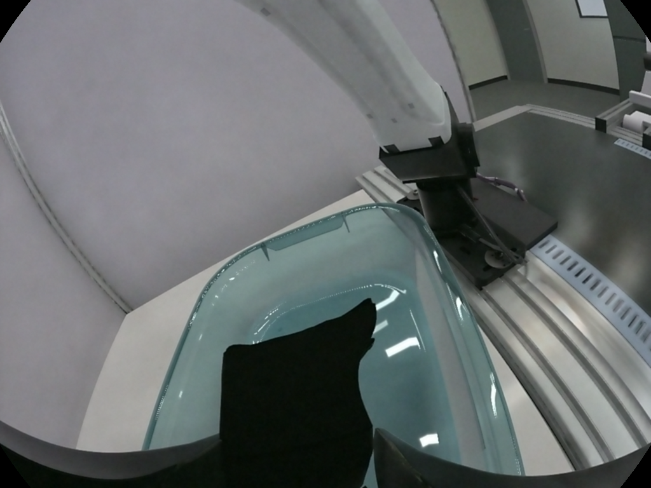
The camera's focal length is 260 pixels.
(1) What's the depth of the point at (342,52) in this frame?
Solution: The depth is 11.7 centimeters.
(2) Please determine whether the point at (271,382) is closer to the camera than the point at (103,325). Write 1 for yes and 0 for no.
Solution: 1
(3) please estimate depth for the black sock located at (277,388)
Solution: The black sock located at (277,388) sits about 8.1 centimeters away.
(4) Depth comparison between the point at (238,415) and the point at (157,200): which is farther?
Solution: The point at (157,200) is the farther one.
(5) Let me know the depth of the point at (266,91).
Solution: Roughly 44.7 centimeters from the viewpoint.
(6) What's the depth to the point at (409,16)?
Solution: 40.0 centimeters, roughly.
